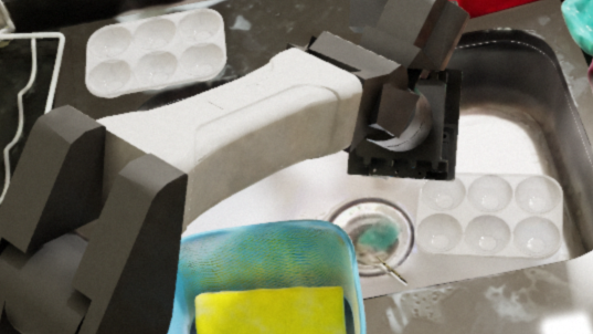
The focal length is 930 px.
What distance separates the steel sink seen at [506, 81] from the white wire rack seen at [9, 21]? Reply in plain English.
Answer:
Somewhere around 56.4 cm.
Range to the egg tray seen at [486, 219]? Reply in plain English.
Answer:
The camera is 97.8 cm from the egg tray seen at [486, 219].
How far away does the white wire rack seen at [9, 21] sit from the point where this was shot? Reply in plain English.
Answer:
It's about 105.1 cm away.
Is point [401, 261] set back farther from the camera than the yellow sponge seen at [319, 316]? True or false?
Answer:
True.
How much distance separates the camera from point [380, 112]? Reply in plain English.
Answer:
It's 63.5 cm away.
